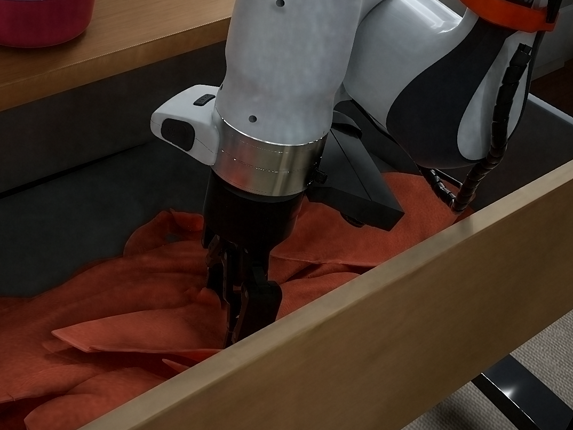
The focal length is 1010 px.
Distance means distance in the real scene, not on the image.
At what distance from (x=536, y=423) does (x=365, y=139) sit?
496 millimetres

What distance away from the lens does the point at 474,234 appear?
0.744 metres

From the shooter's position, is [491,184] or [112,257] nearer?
[112,257]

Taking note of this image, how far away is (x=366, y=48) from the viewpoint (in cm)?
71.2

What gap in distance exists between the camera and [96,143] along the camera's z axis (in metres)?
1.067

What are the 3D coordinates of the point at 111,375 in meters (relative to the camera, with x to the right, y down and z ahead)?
(-0.127, 0.116, 0.732)

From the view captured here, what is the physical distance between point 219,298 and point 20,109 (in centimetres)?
27.3

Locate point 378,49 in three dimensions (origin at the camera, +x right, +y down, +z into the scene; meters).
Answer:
(0.064, -0.116, 0.705)

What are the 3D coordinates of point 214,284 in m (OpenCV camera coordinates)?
(-0.063, 0.061, 0.889)

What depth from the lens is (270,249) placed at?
0.785 meters

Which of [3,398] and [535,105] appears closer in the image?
[3,398]

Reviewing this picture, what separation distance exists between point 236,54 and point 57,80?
0.161 meters

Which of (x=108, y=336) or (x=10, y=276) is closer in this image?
(x=108, y=336)

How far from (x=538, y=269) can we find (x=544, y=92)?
5.240 feet

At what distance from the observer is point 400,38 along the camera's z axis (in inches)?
27.43

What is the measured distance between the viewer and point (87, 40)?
80.8 centimetres

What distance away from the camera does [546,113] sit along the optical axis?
966 millimetres

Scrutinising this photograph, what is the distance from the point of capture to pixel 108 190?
1044 mm

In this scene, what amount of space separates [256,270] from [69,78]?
0.681 ft

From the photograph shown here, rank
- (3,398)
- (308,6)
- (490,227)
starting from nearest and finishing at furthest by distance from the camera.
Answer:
(308,6) < (3,398) < (490,227)

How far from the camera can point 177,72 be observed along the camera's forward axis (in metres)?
1.094

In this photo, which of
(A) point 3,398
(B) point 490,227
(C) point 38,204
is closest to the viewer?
(A) point 3,398

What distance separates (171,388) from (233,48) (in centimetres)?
24.4
